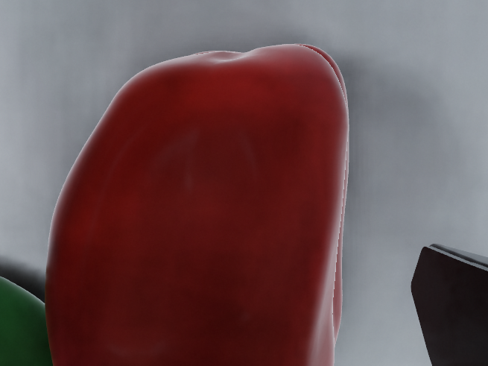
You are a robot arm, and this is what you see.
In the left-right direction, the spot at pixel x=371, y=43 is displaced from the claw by 3.8 cm to the right.
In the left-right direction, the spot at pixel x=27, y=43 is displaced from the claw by 4.2 cm to the left.
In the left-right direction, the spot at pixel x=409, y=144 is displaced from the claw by 4.8 cm to the right.
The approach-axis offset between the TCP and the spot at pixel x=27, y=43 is 6.3 cm.
